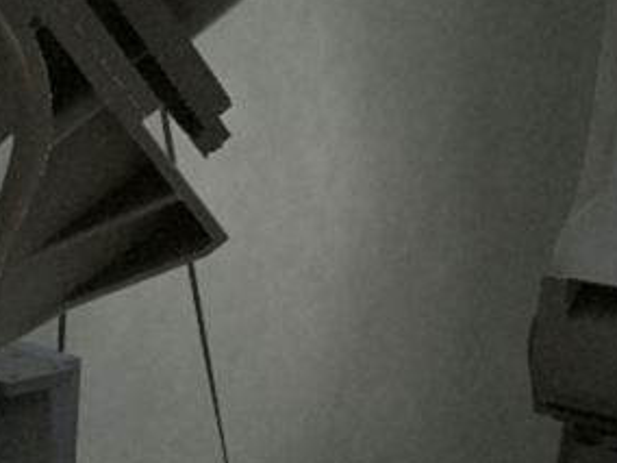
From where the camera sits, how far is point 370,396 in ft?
7.96

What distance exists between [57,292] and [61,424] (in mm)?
631

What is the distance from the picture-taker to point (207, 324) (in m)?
2.04

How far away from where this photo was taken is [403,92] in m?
2.37

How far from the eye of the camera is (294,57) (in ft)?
6.95

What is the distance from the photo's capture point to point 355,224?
7.591ft

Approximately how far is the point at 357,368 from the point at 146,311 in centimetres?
56.1

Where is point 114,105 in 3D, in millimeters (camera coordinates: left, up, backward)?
(48, 31, -347)

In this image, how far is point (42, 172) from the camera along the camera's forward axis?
1.177ft

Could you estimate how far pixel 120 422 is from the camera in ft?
6.27

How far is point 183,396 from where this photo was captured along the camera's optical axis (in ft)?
6.61

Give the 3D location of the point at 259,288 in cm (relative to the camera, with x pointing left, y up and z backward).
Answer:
(7.4, -8.5, -212.7)

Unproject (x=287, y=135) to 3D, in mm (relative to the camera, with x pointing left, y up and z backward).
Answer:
(32, 142, -2132)

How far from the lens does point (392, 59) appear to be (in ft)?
7.65
